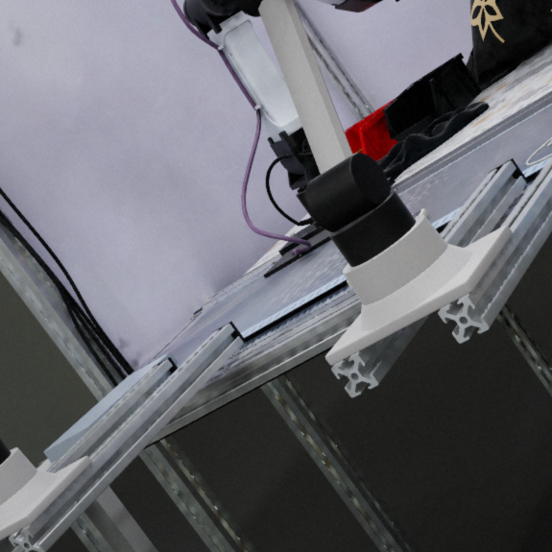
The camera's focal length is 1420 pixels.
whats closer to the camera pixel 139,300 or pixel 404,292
pixel 404,292
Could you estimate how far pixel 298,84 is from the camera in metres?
1.15 m
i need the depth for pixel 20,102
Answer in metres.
2.24 m
